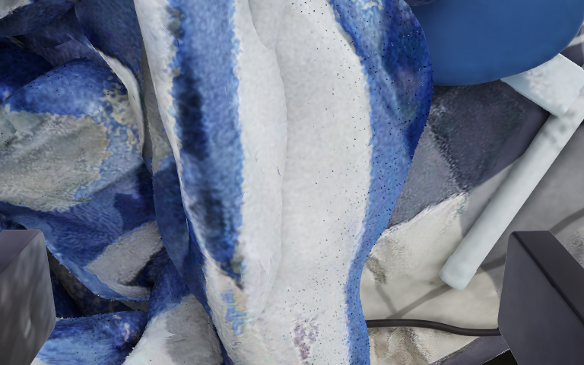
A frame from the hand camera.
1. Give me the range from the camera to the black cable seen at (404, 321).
47.8 centimetres
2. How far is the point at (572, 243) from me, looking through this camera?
45.8 centimetres
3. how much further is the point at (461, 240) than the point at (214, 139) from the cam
21.0 centimetres
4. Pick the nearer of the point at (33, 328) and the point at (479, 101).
The point at (33, 328)
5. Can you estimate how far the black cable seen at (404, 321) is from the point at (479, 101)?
17.5 centimetres
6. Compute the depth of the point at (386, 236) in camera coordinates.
43.6 centimetres
